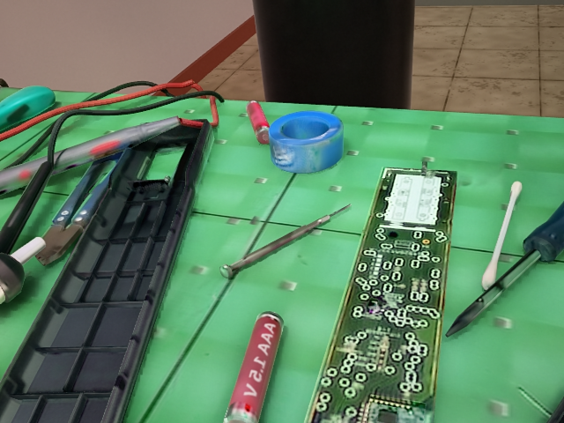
Question: Depth to the green remote circuit board at 382,320, please. I need it in cm.
Answer: 19.3 cm or so.

Question: Based on this photo, what's the distance between the spot at pixel 384,69 and the blue tape roll at 313,131 (cm)?
Answer: That's roughly 14.2 cm.

Question: Please determine how far apart the black remote back case at 80,378 and the grey multimeter probe at 100,148 are. I need it in cm.
Answer: Just about 14.7 cm.

Question: Judge whether the grey multimeter probe at 100,148 lies more than 10 cm away from the camera.
Answer: yes

Question: Need depth of the blue tape roll at 313,131 from the camera. I need it in cm.
Answer: The depth is 30.5 cm.

Question: Guess how far the small blue screwdriver at 536,243 is from the lens. I need it in cm.
Answer: 20.8 cm, roughly.

Question: Distance of the black probe cable at 56,129 from the lens (cm)?
Answer: Somewhere near 28.0 cm.

Question: How far would I have to move to get from the small blue screwdriver at 536,243 to the black probe cable at 56,129 in a straight line (cm)?
Answer: Best guess: 23.2 cm.

